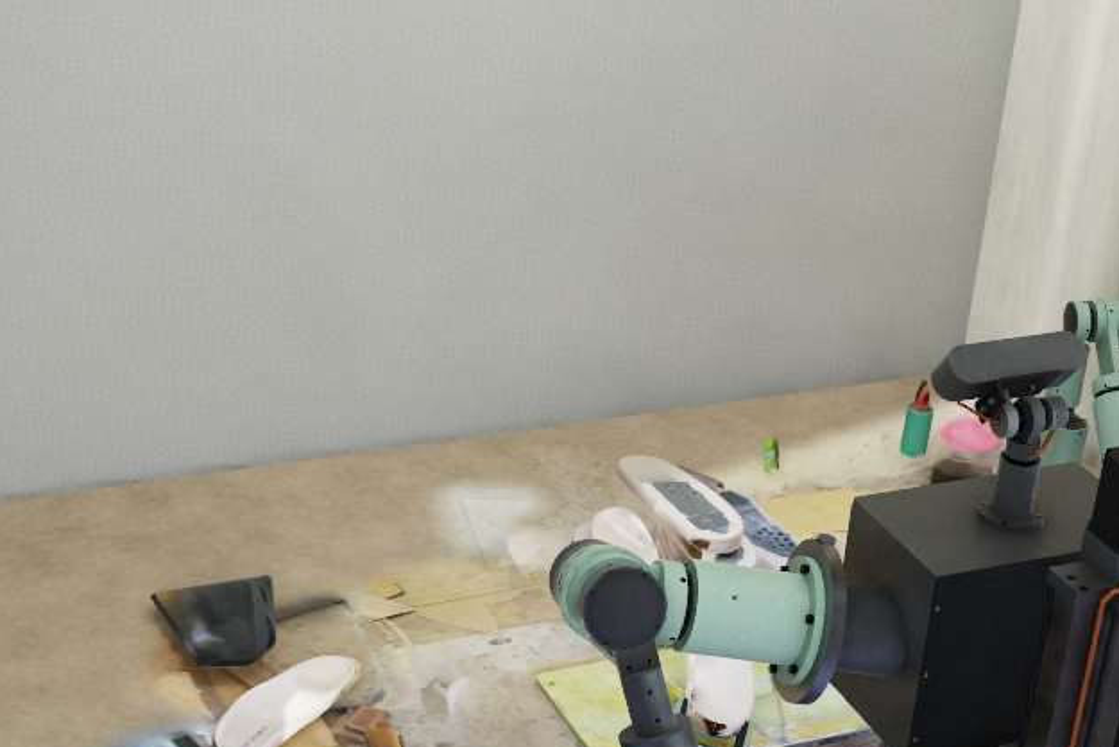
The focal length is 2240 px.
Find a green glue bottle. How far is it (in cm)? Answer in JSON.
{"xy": [917, 414], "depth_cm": 358.6}
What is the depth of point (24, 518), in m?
3.35
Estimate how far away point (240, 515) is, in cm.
338.8
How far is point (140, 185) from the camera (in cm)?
328.0
